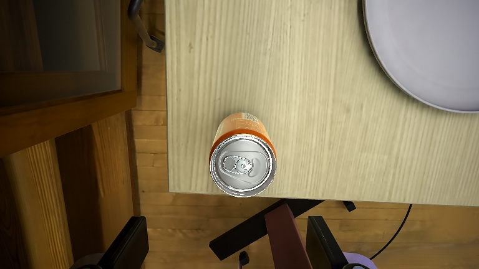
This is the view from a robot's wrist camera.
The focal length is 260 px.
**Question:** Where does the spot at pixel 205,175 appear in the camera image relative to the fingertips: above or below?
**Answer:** above

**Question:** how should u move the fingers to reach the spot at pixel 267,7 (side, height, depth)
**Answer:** right 3.5 cm; up 14.8 cm; forward 16.6 cm

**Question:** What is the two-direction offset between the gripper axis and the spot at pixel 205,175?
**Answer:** left 3.6 cm; down 4.5 cm

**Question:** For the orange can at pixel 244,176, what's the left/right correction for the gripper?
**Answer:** right 1.0 cm

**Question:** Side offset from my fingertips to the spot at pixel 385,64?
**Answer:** right 16.0 cm

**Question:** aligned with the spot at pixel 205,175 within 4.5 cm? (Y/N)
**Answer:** N

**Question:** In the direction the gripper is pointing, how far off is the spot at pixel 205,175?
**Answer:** approximately 16.5 cm

